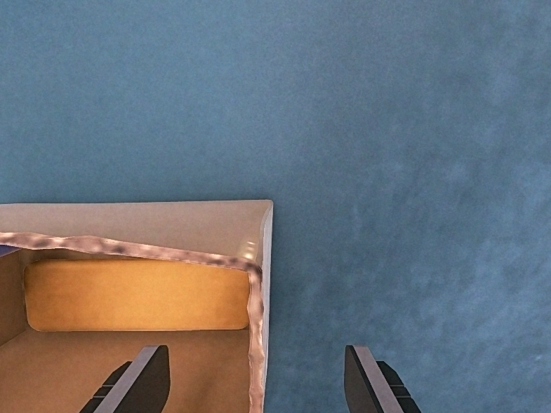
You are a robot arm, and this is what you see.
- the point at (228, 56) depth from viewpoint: 21.5 centimeters
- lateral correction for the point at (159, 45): Left
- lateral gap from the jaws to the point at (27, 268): 20.4 centimeters to the left
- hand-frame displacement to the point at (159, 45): 8.7 centimeters to the left / 17.5 centimeters up / 14.1 centimeters forward
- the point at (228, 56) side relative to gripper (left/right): Left
